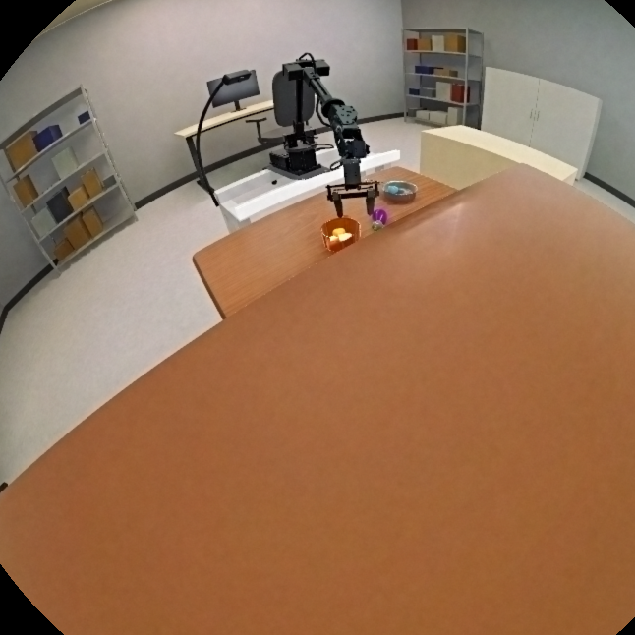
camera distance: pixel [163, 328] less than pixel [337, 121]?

nope

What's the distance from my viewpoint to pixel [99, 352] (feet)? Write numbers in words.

five feet

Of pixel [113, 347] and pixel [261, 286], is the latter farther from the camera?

nope

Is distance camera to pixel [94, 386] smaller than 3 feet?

nope

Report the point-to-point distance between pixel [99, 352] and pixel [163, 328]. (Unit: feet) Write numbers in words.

two feet

